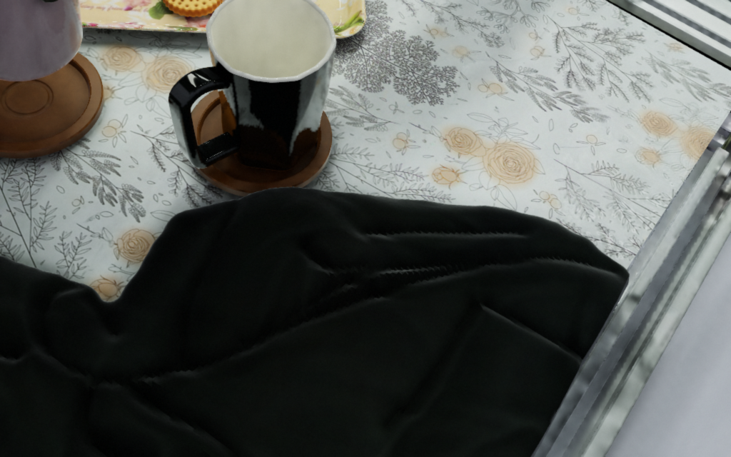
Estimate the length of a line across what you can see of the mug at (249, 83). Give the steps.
Real span ≈ 10.3 cm
Edges: (177, 81), (328, 86)
Span in the image = √((328 − 177)² + (86 − 81)²) = 151 px
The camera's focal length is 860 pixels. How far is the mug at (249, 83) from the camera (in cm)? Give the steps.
Distance = focal length × real span ÷ span in the image = 860 × 10.3 ÷ 151 = 58.7 cm
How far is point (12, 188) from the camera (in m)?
0.61
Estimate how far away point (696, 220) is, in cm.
73.1
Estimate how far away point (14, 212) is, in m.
0.60
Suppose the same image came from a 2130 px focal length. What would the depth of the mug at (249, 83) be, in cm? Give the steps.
Distance = focal length × real span ÷ span in the image = 2130 × 10.3 ÷ 151 = 145.3 cm
